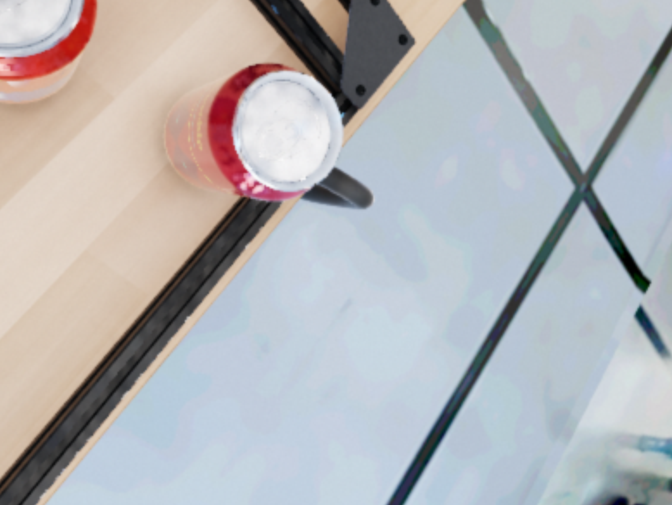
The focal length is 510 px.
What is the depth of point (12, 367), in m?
0.288
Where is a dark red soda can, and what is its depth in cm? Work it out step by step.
Pixel: (256, 140)
Opposite edges: (243, 197), (265, 62)
Size in the image = √((265 − 243)² + (197 − 62)²) = 137 px
True size ≈ 6.3 cm
Depth = focal length × true size ÷ size in the image = 510 × 6.3 ÷ 137 = 23.5 cm
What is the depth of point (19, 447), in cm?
29.4
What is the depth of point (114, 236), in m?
0.309
